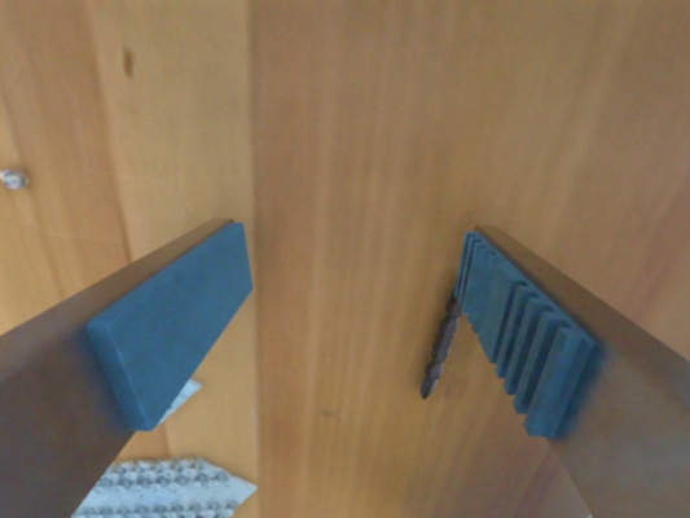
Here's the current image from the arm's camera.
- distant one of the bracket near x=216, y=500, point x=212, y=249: the bracket near x=216, y=500
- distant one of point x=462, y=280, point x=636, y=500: point x=462, y=280
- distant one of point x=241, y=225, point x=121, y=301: point x=241, y=225
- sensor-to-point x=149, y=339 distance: 1.9 inches
